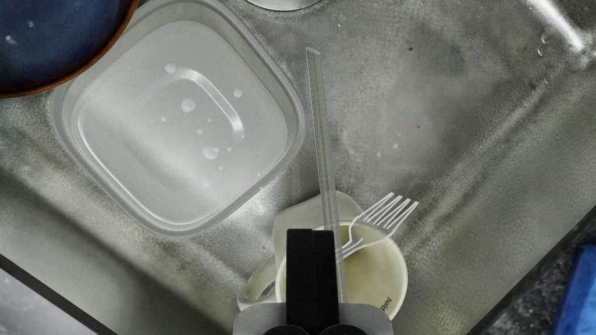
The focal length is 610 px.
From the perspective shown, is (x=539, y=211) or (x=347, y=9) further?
(x=347, y=9)

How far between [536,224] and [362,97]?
0.165m

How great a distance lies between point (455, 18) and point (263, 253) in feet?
0.826

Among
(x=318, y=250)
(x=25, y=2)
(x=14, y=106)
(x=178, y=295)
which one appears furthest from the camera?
(x=178, y=295)

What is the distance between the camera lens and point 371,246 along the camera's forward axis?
491mm

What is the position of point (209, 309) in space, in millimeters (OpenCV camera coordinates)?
(-74, 119, 512)

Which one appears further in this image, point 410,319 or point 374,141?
point 374,141

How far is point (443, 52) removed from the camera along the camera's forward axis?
0.500 meters

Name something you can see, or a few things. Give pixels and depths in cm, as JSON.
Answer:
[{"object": "fork", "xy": [362, 232], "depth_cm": 41.0}, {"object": "clear straw", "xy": [321, 125], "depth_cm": 41.8}, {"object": "clear plastic container", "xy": [184, 97], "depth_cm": 43.0}]

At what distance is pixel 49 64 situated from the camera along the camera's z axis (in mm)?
443

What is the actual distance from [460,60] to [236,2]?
7.43 inches

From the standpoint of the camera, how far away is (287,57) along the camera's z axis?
0.487 meters

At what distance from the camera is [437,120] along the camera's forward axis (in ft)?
1.689

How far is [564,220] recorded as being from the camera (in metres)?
0.424

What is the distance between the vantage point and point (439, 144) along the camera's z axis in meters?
0.520

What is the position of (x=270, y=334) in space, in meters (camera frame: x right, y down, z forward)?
(-0.006, 0.035, 0.128)

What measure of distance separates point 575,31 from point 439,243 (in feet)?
0.682

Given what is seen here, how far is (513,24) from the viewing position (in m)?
0.502
